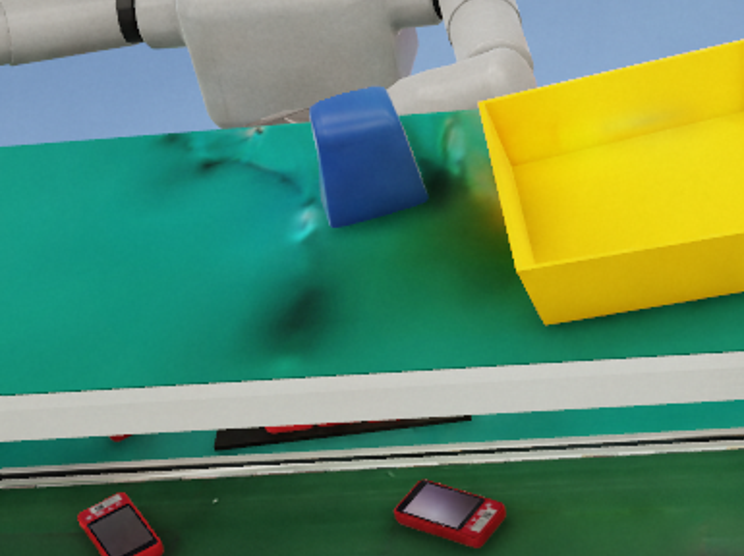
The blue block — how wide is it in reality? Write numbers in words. Nine centimetres
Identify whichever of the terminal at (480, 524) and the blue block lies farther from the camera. The terminal
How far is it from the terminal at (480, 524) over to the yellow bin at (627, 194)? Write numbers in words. Fifty-three centimetres
